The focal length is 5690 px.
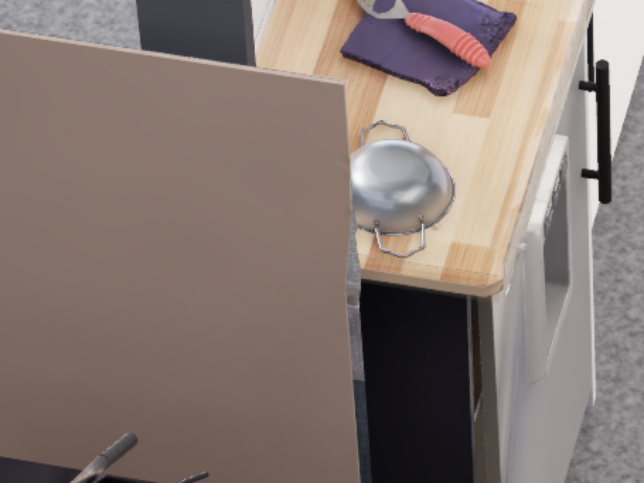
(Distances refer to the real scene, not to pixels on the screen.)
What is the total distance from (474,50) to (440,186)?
147 millimetres

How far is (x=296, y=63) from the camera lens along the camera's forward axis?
4.61 metres

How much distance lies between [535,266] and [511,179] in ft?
0.56

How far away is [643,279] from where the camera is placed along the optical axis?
5231mm

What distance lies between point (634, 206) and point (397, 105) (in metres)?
0.76

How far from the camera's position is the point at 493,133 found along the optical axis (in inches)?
179.00

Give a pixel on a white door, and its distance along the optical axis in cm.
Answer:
(555, 274), 481.9 cm

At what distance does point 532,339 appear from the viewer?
4734mm

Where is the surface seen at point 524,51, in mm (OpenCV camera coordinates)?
(164, -153, 4604)

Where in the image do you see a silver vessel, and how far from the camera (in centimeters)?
(411,196), 447.3 centimeters

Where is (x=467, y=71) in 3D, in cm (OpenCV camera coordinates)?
(11.7, -13.7, 458.0)

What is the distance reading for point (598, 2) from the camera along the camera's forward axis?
5.07 meters

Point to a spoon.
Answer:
(476, 57)

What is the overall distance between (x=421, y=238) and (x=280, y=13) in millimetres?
274

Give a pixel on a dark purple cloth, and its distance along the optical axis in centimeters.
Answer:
(398, 50), 460.3 centimeters

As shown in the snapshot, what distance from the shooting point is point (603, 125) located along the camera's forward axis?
4.81 m

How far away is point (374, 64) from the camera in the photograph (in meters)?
4.59

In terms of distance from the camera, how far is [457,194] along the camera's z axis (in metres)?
4.50
